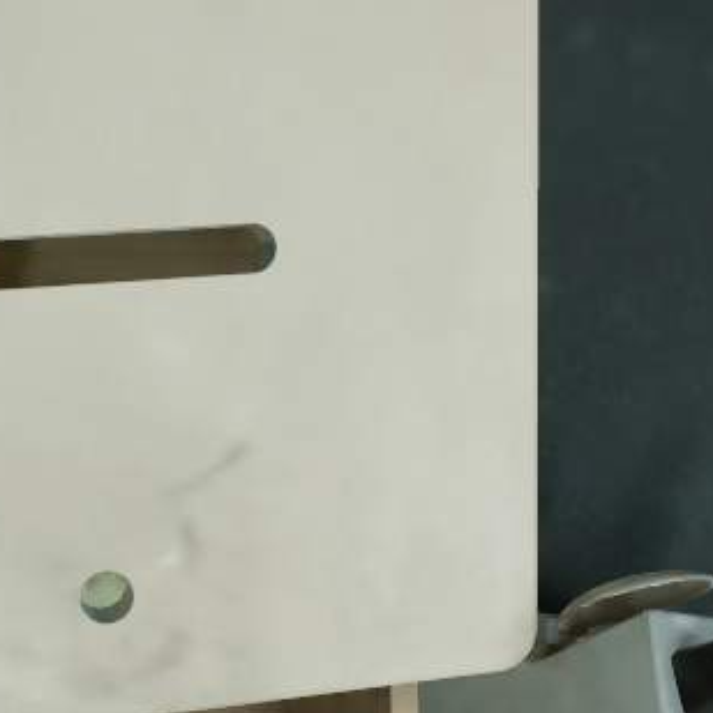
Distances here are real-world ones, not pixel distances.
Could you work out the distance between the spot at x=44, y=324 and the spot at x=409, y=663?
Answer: About 0.084 metres.
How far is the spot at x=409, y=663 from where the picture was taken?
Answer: About 0.186 metres.
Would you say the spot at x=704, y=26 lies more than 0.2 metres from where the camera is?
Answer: Yes.
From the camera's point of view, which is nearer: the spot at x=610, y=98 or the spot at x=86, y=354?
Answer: The spot at x=86, y=354.
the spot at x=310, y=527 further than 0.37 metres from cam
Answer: No.
